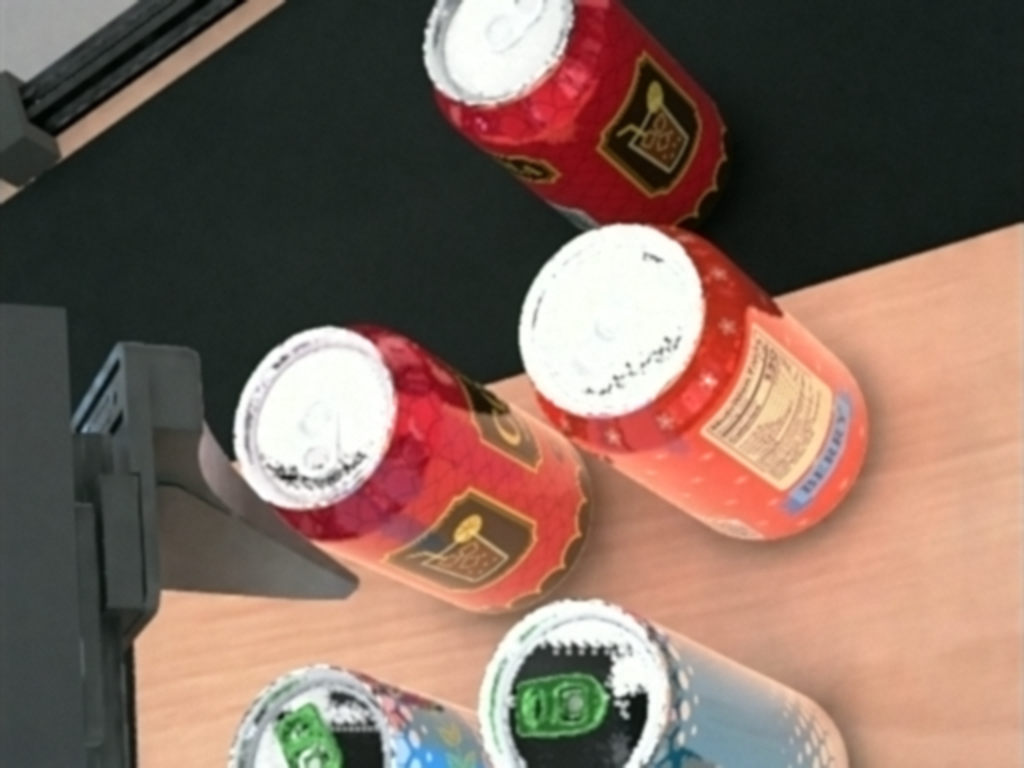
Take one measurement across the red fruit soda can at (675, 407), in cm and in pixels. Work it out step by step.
Physical size ≈ 6.3 cm
Endpoints: (630, 476), (757, 286)
Size in the image = √((757 - 630)² + (476 - 286)²) = 229 px
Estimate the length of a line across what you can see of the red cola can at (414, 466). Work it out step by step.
Physical size ≈ 6.4 cm
Endpoints: (356, 562), (470, 378)
Size in the image = √((470 - 356)² + (562 - 378)²) = 216 px
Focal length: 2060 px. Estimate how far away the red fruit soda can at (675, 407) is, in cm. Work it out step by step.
Distance = focal length · physical size / size in the image = 2060 · 6.3 / 229 = 56.7 cm
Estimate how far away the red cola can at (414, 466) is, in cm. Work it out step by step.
Distance = focal length · physical size / size in the image = 2060 · 6.4 / 216 = 61.0 cm
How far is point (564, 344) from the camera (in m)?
0.558
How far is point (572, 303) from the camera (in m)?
0.561
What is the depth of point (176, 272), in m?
0.852
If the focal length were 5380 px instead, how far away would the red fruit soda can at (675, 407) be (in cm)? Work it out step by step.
Distance = focal length · physical size / size in the image = 5380 · 6.3 / 229 = 148.0 cm
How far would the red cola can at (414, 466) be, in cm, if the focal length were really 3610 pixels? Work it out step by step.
Distance = focal length · physical size / size in the image = 3610 · 6.4 / 216 = 107.0 cm
